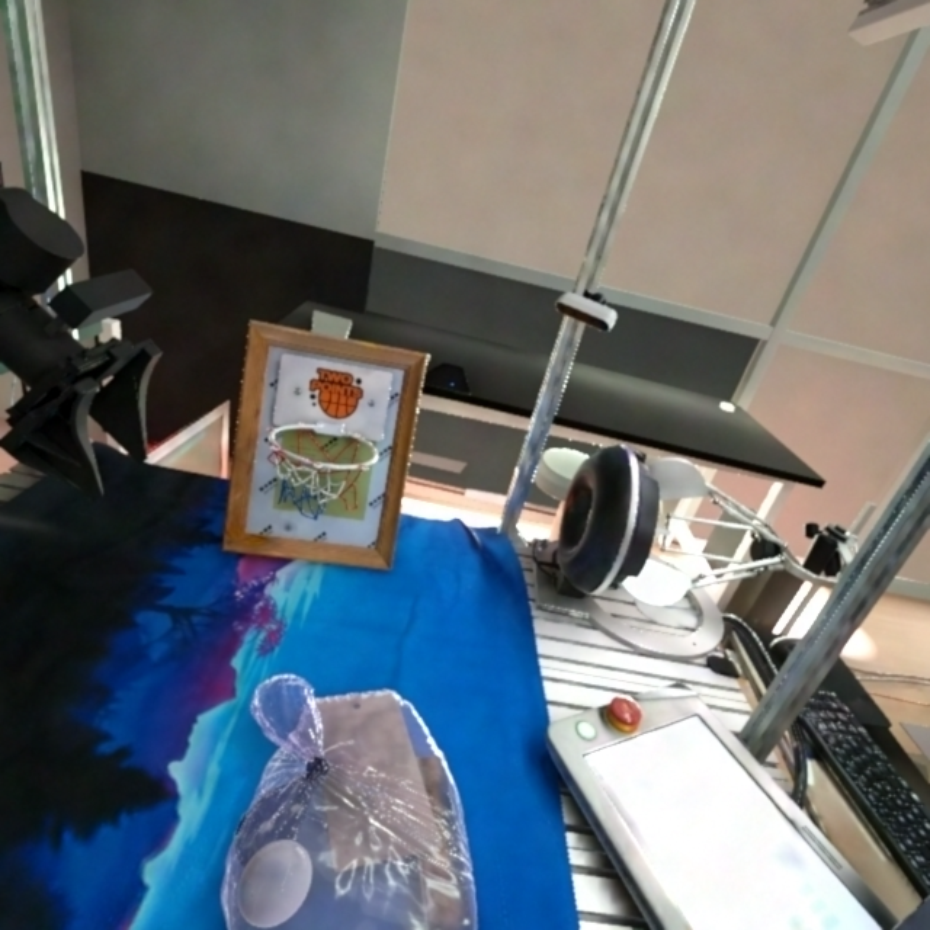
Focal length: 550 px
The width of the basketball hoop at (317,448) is 258 millimetres.
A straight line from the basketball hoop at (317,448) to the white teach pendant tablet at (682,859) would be 676 millimetres long.
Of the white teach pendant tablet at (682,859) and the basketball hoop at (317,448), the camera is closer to the white teach pendant tablet.
